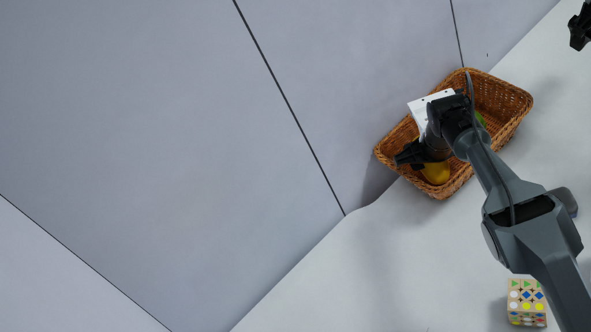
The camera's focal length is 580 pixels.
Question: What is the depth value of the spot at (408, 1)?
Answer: 102.9 cm.

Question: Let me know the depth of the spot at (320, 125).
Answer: 102.5 cm.

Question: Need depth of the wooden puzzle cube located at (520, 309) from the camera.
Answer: 89.2 cm.

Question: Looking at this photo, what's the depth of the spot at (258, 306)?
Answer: 112.6 cm.

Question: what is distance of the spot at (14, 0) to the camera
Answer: 62.8 cm.

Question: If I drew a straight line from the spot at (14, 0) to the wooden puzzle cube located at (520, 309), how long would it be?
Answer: 81.4 cm.

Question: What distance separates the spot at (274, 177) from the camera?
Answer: 101.0 cm.

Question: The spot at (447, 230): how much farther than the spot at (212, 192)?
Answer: 15.1 cm.

